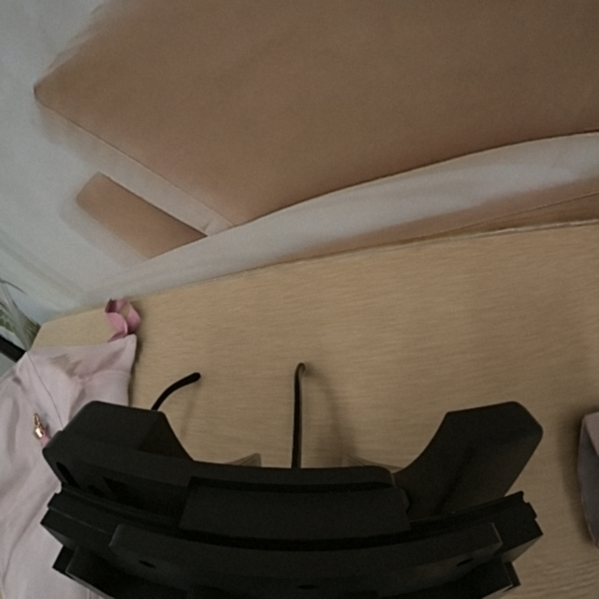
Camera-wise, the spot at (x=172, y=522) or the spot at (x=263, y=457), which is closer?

spot at (x=172, y=522)

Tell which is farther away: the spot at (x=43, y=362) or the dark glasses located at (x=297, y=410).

spot at (x=43, y=362)

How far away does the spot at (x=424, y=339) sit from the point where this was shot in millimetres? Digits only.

191

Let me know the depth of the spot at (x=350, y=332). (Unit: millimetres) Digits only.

220

